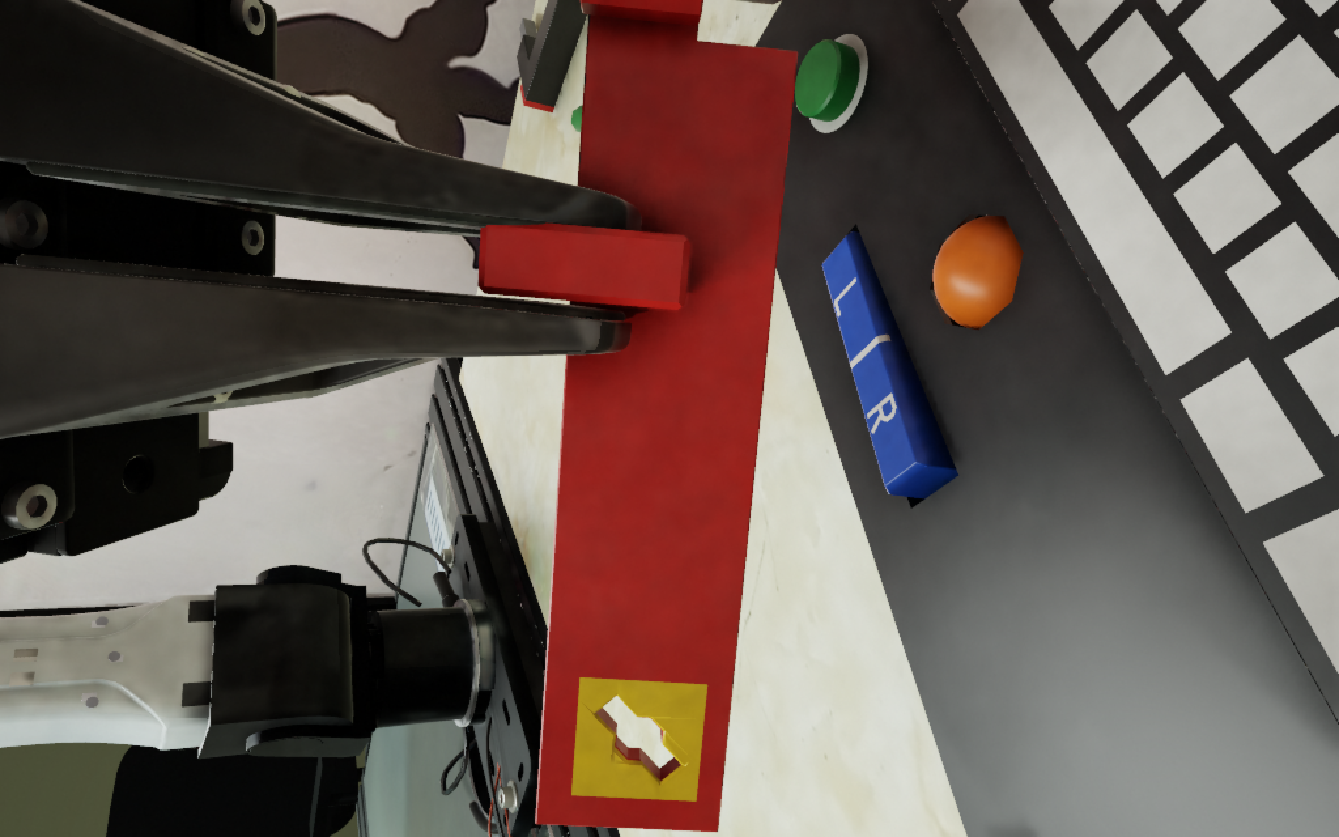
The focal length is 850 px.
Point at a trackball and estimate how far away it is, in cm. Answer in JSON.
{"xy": [981, 288], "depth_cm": 15.2}
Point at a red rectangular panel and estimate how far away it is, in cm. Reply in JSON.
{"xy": [685, 451], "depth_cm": 14.0}
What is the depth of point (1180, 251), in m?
0.12
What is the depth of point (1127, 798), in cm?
12.6
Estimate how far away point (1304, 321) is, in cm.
10.3
